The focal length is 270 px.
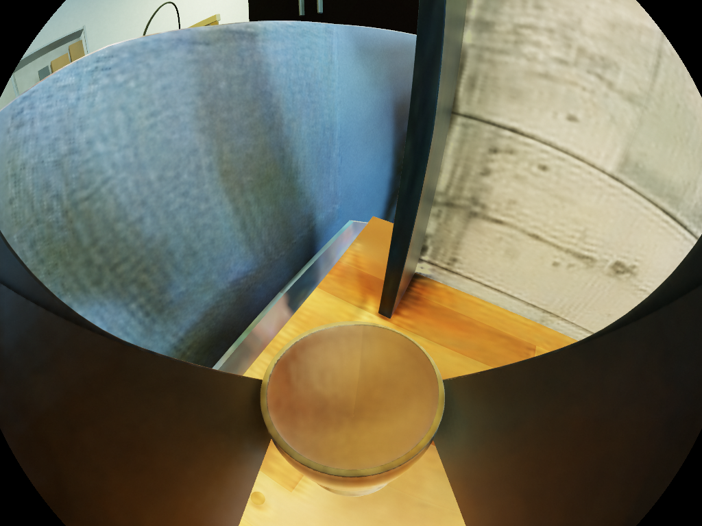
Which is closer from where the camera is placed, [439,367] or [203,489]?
[203,489]

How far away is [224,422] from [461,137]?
0.144 metres

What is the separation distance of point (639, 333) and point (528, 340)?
0.588ft

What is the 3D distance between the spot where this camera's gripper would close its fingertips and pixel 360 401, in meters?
0.004

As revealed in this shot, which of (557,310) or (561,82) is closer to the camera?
(561,82)

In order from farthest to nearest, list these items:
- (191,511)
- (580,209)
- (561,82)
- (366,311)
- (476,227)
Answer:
(366,311), (476,227), (580,209), (561,82), (191,511)

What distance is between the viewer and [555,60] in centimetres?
6.5

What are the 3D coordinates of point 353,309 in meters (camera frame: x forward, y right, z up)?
(0.177, 0.002, -0.031)

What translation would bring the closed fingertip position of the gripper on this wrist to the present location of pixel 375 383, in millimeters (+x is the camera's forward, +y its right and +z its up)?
(2, 8, 4)

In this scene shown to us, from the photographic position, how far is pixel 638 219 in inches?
3.14

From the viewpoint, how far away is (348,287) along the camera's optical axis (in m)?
0.189

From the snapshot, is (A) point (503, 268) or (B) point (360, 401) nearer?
(B) point (360, 401)

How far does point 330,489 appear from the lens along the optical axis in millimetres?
74

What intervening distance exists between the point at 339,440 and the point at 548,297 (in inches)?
6.33

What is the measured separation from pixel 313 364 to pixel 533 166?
0.131 meters

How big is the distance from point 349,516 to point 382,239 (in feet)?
0.654

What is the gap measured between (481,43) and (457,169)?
0.223 feet

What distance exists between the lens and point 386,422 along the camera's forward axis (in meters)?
0.068

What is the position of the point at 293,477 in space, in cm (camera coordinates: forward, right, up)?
(10.4, -2.9, -11.0)

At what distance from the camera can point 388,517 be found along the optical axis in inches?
3.51

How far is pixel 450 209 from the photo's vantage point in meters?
0.148

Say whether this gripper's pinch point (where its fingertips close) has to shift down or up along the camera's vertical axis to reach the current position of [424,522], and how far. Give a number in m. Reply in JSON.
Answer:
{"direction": "down", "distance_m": 0.088}

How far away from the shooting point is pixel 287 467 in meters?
0.108

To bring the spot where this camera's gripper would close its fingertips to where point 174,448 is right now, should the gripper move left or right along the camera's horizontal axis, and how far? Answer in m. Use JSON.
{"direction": "left", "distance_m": 0.025}

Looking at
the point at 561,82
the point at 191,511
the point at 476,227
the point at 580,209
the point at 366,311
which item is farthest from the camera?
the point at 366,311

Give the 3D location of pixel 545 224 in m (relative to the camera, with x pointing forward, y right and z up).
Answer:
(0.119, 0.107, 0.021)

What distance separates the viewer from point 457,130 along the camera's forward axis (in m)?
0.114
